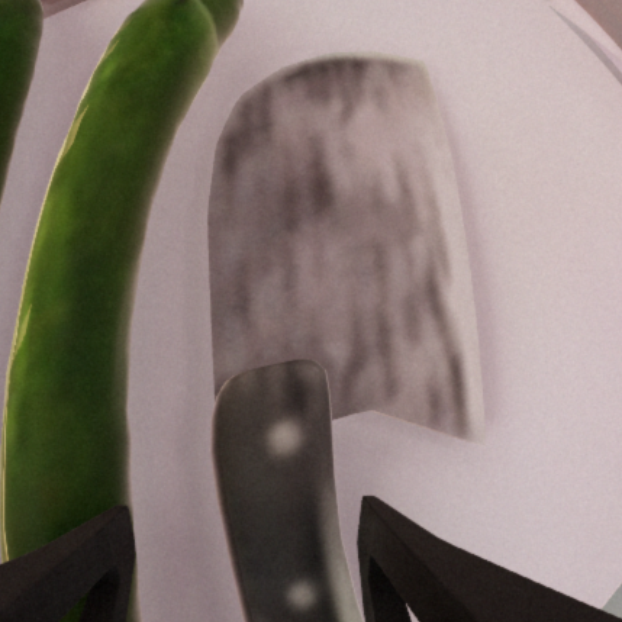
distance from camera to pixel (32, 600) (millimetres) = 59
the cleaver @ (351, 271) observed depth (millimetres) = 160
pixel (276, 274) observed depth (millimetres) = 152
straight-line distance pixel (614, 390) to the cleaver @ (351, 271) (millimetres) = 120
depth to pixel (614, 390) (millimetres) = 188
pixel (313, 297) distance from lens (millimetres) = 153
